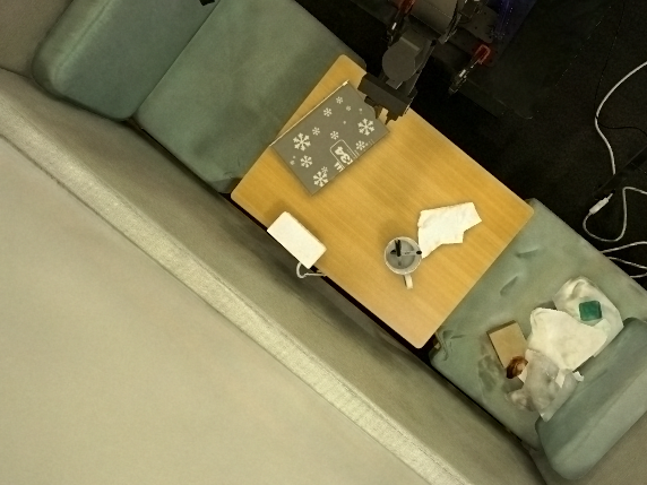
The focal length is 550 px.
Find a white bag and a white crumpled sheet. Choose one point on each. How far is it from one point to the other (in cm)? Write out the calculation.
White bag: at (559, 338), depth ≈ 165.7 cm
White crumpled sheet: at (439, 233), depth ≈ 141.9 cm
Offset across the image ≈ 49.8 cm
Depth offset = 165.7 − 141.9 = 23.8 cm
Total distance = √(offset across the image² + depth offset²) = √(49.8² + 23.8²) = 55.2 cm
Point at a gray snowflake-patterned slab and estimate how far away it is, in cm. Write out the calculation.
Location: (315, 152)
Edge pixels: (308, 112), (351, 163)
Span in pixels = √((351 − 308)² + (163 − 112)²) = 67 px
Actual span ≈ 17.2 cm
Distance = focal length × actual span / span in pixels = 550 × 17.2 / 67 = 141.2 cm
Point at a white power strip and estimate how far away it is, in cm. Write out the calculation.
Location: (282, 228)
Edge pixels: (276, 220), (317, 258)
Span in pixels = √((317 − 276)² + (258 − 220)²) = 56 px
Actual span ≈ 14.1 cm
Distance = focal length × actual span / span in pixels = 550 × 14.1 / 56 = 138.5 cm
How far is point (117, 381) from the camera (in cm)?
68.9
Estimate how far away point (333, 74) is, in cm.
141.7
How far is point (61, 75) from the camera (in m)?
1.358
